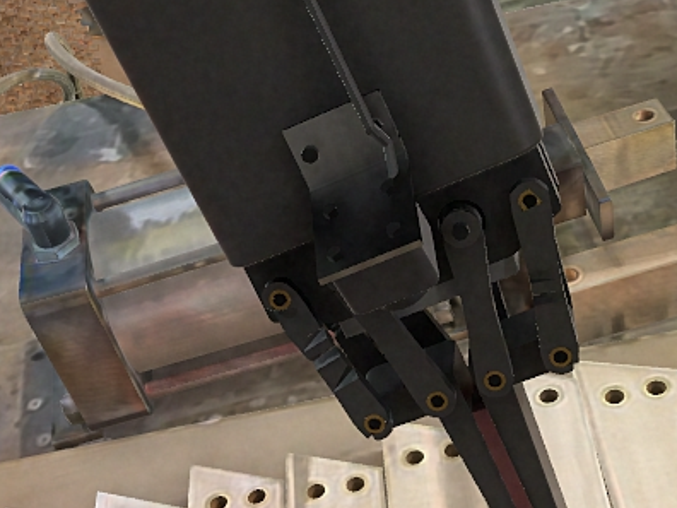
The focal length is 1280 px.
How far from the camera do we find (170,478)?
606 millimetres

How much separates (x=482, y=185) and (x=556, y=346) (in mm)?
49

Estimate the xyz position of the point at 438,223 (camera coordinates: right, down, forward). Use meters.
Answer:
(0.027, -0.008, 0.351)

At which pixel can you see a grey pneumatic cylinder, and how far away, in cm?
(122,260), 60.7 cm

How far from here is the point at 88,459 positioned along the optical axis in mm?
628

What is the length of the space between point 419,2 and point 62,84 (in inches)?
24.19

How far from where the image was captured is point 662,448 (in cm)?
50.0

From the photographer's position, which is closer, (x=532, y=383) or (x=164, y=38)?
(x=164, y=38)

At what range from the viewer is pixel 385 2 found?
1.048 feet

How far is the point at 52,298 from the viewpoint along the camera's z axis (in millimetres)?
585

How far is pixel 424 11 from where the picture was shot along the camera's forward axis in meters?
0.319

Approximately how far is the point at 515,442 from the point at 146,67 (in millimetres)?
147

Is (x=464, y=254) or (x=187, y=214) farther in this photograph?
(x=187, y=214)

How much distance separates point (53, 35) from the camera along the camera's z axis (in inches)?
31.18

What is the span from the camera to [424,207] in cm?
34.6

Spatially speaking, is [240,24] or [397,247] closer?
[397,247]

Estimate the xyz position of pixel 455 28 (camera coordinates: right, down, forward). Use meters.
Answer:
(0.029, -0.055, 0.320)

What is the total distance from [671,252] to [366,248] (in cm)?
32.7
